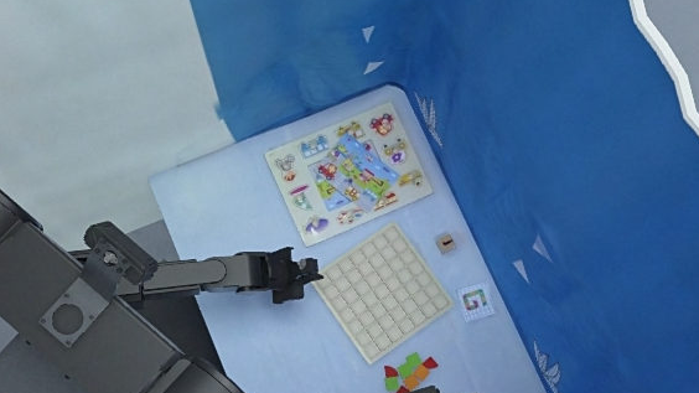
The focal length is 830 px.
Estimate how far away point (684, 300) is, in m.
1.012
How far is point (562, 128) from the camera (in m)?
1.123
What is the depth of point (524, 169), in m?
1.299
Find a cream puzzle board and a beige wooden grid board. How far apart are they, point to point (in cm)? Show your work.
Cream puzzle board: at (325, 179), depth: about 173.7 cm
Beige wooden grid board: at (361, 294), depth: about 170.1 cm
Offset in the image plane: about 25.3 cm
Depth offset = 173.7 - 170.1 = 3.6 cm
Straight-line distance = sqrt(offset in the image plane^2 + depth offset^2) = sqrt(25.3^2 + 3.6^2) = 25.6 cm
